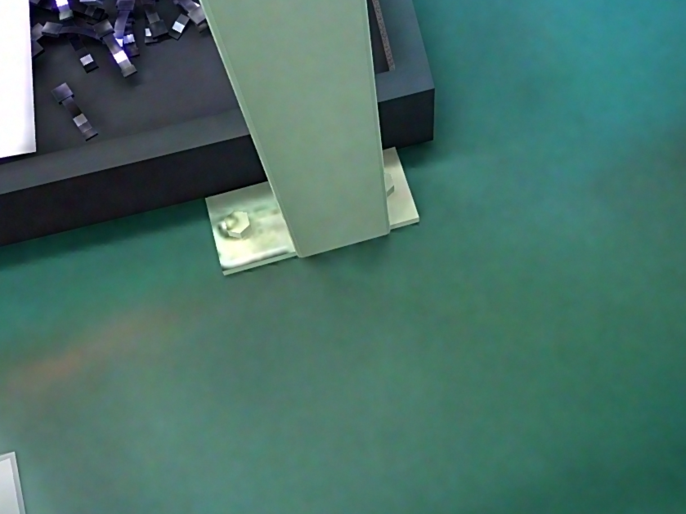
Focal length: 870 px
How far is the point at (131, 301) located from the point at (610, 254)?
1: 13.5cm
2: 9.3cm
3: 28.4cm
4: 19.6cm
4
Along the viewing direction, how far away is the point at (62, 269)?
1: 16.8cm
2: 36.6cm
2
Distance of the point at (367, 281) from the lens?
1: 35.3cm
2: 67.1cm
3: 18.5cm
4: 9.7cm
1
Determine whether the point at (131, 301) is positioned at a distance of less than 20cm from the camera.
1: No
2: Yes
1
